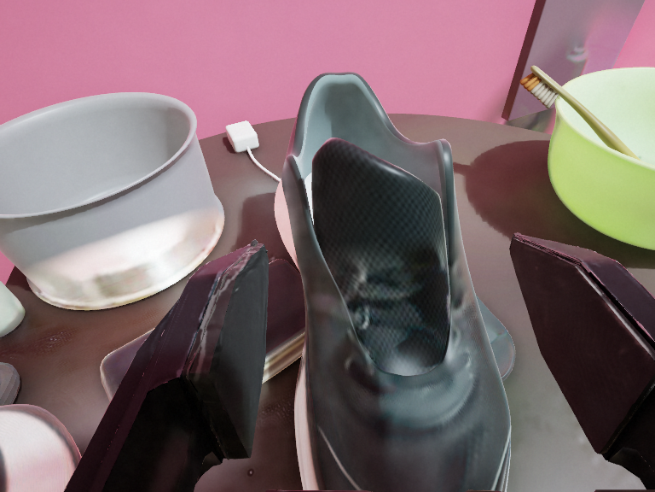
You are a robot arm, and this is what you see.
[INFO] the white charger at (x=238, y=136) depth from viewpoint: 42.6 cm.
[INFO] depth of the black sneaker at (x=367, y=372): 16.2 cm.
[INFO] depth at pixel (x=235, y=217): 35.5 cm.
[INFO] the pot at (x=99, y=220) range from camera: 23.6 cm.
